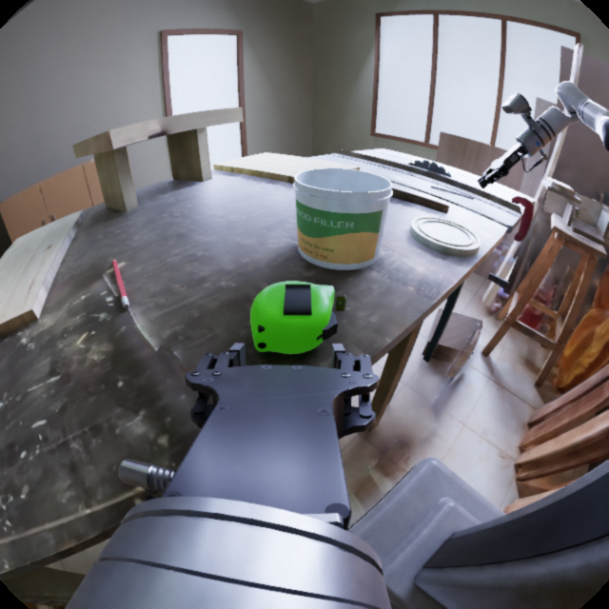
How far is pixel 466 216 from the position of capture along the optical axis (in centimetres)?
47.0

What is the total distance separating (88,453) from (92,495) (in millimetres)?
32

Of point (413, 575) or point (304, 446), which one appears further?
point (413, 575)

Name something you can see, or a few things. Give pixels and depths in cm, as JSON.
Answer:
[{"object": "pale wooden board", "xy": [40, 251], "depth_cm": 34.8}, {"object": "green tape measure", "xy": [284, 320], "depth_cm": 19.6}, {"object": "white round plastic tub", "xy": [347, 198], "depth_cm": 25.2}]

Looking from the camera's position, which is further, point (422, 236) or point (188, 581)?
point (422, 236)

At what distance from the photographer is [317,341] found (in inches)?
8.15

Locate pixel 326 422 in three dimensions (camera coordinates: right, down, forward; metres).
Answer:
(0.007, 0.038, 0.086)

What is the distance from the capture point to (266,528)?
3.1 cm

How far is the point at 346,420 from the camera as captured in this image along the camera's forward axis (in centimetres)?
12.1

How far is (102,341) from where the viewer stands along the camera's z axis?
0.219 metres

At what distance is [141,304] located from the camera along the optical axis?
10.24 inches

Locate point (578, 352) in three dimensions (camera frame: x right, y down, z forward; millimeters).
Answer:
(1374, 241, 933)

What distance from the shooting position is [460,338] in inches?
50.33

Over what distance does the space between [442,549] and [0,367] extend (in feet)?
2.752

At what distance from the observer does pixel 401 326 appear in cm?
23.8

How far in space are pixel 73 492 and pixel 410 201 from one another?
617 mm

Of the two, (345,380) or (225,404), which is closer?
(225,404)

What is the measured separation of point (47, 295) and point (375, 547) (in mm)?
821
